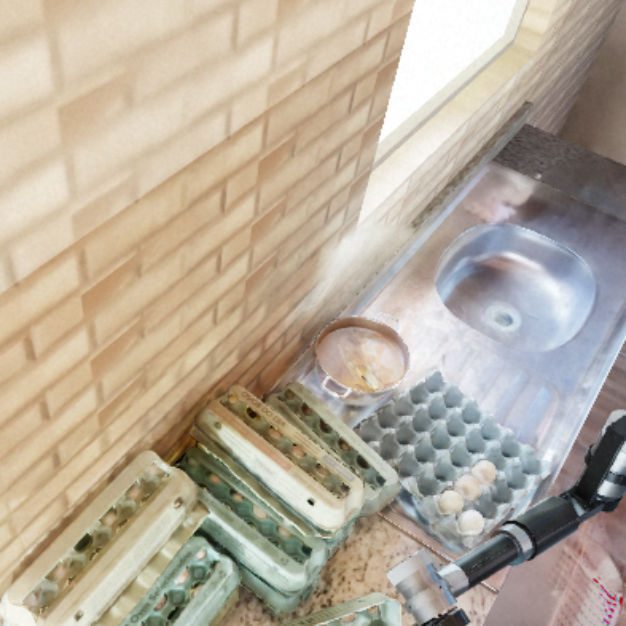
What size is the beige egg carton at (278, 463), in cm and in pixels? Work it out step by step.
Physical size: about 29.1 cm
Edge pixels: (205, 405), (349, 520)
Size in the image = sqrt((349 - 205)^2 + (520 - 405)^2) = 184 px
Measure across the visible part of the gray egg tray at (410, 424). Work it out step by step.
Physical size: about 30.4 cm
Edge pixels: (398, 395), (512, 509)
Size in the image = sqrt((512 - 398)^2 + (509 - 395)^2) = 161 px
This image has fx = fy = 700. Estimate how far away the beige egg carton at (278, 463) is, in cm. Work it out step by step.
Depth = focal length * physical size / size in the image = 700 * 29.1 / 184 = 110.7 cm
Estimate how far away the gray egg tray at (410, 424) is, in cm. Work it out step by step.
Depth = focal length * physical size / size in the image = 700 * 30.4 / 161 = 132.2 cm
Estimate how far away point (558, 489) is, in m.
2.47
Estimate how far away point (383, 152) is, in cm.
151.2
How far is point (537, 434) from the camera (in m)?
1.44
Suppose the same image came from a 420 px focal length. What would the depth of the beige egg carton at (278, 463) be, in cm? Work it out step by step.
Depth = focal length * physical size / size in the image = 420 * 29.1 / 184 = 66.4 cm
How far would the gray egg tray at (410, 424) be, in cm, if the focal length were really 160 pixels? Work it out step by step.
Depth = focal length * physical size / size in the image = 160 * 30.4 / 161 = 30.2 cm
